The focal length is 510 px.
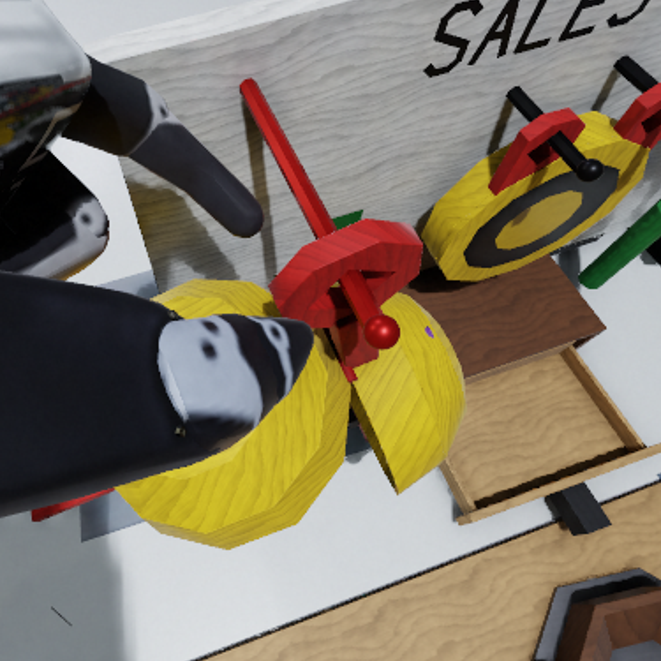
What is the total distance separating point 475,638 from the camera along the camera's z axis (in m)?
0.334

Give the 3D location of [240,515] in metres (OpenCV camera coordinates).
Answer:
(-0.032, 0.060, 0.169)

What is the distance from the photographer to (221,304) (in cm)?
17.6

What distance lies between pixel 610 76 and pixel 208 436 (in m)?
0.273

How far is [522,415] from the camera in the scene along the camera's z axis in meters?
0.388

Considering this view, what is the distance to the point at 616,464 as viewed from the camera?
361 millimetres

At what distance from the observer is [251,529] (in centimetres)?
18.0

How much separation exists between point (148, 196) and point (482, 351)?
240 millimetres

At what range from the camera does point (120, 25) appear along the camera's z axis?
52.9 cm

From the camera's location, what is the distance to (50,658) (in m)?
0.283

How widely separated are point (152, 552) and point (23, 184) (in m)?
0.287

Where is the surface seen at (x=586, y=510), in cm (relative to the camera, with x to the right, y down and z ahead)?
(13.8, 10.2, 34.8)

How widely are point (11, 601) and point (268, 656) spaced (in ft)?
0.524

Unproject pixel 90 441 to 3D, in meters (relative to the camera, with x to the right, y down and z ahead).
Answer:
(-0.030, 0.013, 0.058)

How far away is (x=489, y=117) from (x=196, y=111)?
144 mm

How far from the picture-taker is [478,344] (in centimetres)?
35.9

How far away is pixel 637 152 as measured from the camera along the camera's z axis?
273 millimetres

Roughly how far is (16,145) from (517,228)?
267 millimetres
